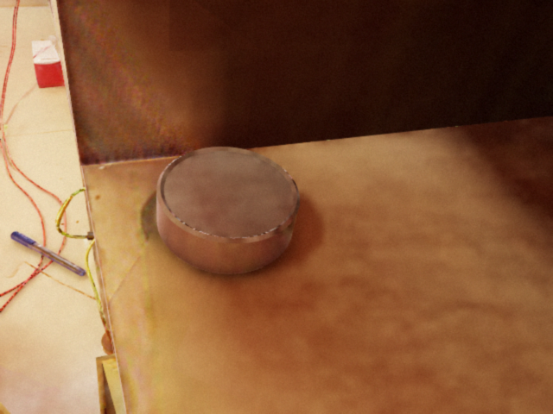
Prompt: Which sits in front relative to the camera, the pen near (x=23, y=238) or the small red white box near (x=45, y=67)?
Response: the pen

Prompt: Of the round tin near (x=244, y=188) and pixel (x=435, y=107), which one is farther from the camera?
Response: pixel (x=435, y=107)

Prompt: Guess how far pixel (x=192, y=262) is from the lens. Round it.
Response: around 27 centimetres

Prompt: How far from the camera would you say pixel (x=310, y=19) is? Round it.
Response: around 30 centimetres

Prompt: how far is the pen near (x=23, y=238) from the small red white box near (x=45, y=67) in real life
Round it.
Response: around 49 centimetres

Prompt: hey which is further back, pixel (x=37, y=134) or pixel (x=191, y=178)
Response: pixel (x=37, y=134)

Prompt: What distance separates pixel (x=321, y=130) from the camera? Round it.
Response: around 37 centimetres

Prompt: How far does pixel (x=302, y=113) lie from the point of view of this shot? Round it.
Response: around 35 centimetres

